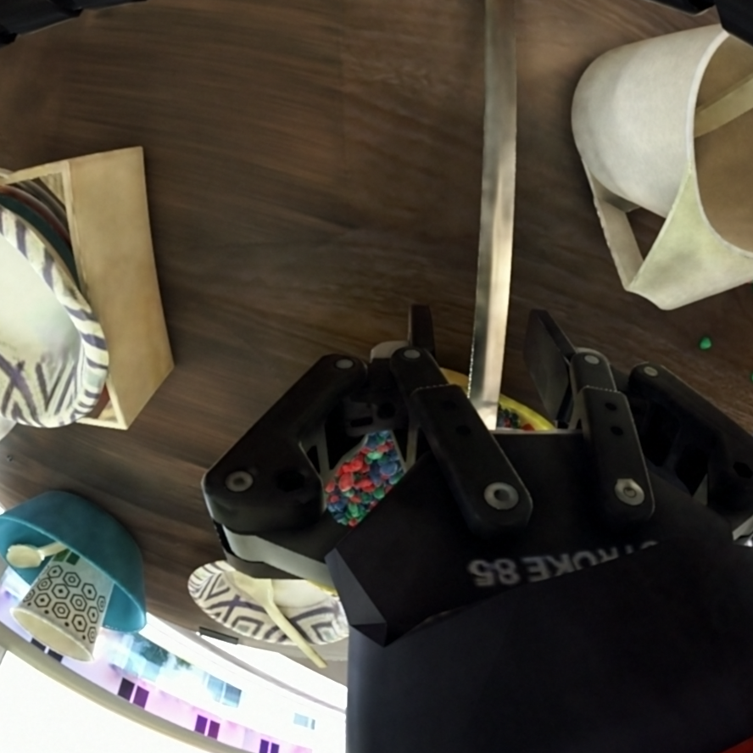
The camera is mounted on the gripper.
* **wrist-cam gripper alignment to the silver ladle near (499, 47):** 9 millimetres to the right, 107 millimetres up
* **the spoon near (266, 593) in-plane TCP correction:** 149 millimetres to the left, 289 millimetres down
* **the silver ladle near (499, 47) forward distance from tips along the gripper's pointing direction:** 32 millimetres
* **the point at (743, 325) L-R distance from jaws:** 195 millimetres to the right
* **sideways move to the point at (326, 313):** 68 millimetres to the left
* **the spoon near (266, 593) axial distance ahead of gripper:** 43 millimetres
